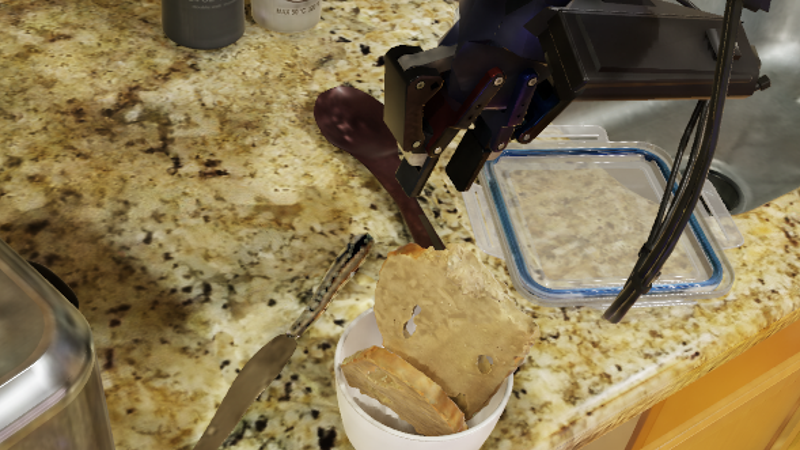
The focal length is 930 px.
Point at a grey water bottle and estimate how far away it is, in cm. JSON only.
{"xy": [197, 7], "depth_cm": 81.2}
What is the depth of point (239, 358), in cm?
60.5
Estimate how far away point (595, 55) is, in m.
0.40
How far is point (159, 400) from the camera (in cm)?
57.3
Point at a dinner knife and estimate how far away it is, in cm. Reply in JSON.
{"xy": [349, 264], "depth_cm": 66.6}
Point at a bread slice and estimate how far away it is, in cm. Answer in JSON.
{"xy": [471, 317], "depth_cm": 53.1}
